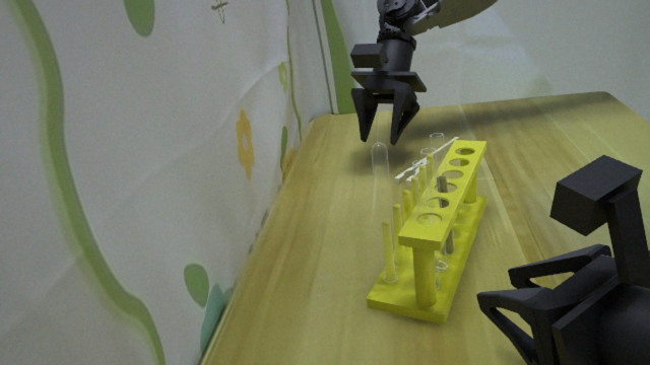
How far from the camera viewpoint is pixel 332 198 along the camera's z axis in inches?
27.44

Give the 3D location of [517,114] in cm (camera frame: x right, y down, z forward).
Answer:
(36.4, -13.0, 90.6)

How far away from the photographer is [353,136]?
0.913 metres

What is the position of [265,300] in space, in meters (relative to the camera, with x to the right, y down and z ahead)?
(-0.063, 0.125, 0.508)

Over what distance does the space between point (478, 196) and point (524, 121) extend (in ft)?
1.056

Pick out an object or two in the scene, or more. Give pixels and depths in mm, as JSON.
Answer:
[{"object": "yellow test tube rack", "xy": [416, 274], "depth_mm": 437}, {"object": "empty glass test tube", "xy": [376, 153], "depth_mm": 426}]

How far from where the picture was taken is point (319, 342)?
0.443 meters

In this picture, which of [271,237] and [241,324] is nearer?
[241,324]

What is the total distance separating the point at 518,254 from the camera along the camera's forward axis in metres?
0.521

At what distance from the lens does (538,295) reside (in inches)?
11.42

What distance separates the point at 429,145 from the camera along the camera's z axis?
2.708 feet

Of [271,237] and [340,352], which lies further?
[271,237]

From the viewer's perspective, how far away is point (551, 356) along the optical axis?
0.287 meters

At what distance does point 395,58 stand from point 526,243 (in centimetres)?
33.4

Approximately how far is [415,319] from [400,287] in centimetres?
3.8

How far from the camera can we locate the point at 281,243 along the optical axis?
60.4 cm

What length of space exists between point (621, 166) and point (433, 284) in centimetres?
21.3
